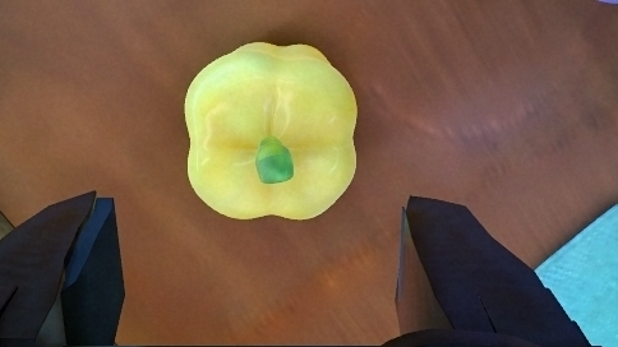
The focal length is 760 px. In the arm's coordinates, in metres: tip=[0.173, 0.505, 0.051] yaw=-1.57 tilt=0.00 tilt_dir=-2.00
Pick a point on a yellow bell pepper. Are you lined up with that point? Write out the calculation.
Yellow bell pepper: pixel (245, 162)
Going straight down, the gripper lands at: (266, 170)
Offset right in the picture ≈ -0.006 m
Offset up in the picture ≈ -0.003 m
Picture right, in the arm's axes = (cos(yaw), sin(yaw)) = (cos(-1.57), sin(-1.57)) = (0.001, -1.000)
Picture up, in the arm's axes = (-sin(yaw), cos(yaw)) = (1.000, 0.001)
Move = offset right × picture right + offset up × picture up = -0.006 × (0.001, -1.000) + (-0.003) × (1.000, 0.001) = (-0.003, 0.006) m
New position = tip + move = (0.173, 0.505) + (-0.003, 0.006) = (0.170, 0.511) m
Length of the move = √((-0.003)² + 0.006²) = 0.007 m
Lined up (within 0.02 m)? 0.007 < 0.02, so yes
